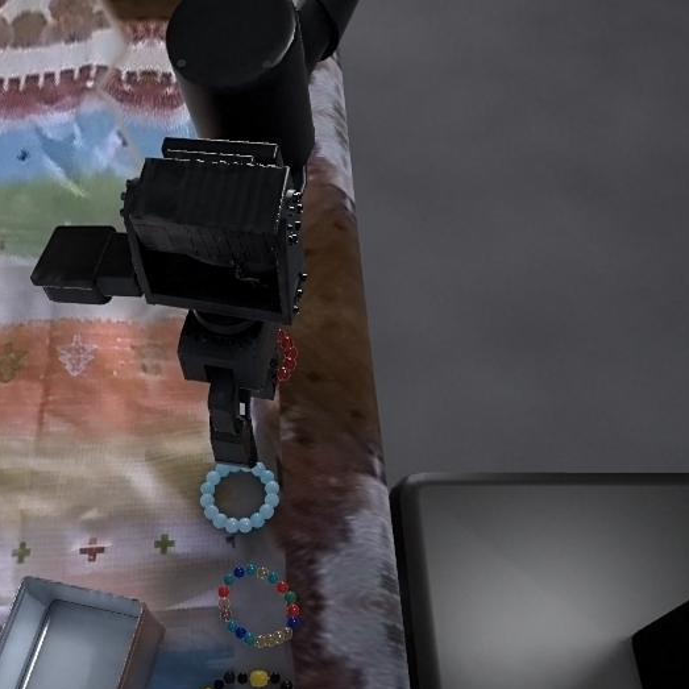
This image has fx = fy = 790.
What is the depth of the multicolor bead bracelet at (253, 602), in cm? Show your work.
Real size ≈ 6.8 cm
Endpoints: (233, 573), (282, 641)
Size in pixels = √((282 − 233)² + (641 − 573)²) = 84 px
Depth = focal length × real size ÷ size in pixels = 790 × 6.8 ÷ 84 = 64.0 cm
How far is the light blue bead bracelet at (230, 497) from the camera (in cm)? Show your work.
Real size ≈ 6.6 cm
Endpoints: (201, 497), (277, 497)
Size in pixels = 277 − 201 = 76 px
Depth = focal length × real size ÷ size in pixels = 790 × 6.6 ÷ 76 = 68.6 cm
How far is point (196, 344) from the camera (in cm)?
52.1
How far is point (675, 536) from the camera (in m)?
0.973
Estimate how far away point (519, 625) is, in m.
0.918
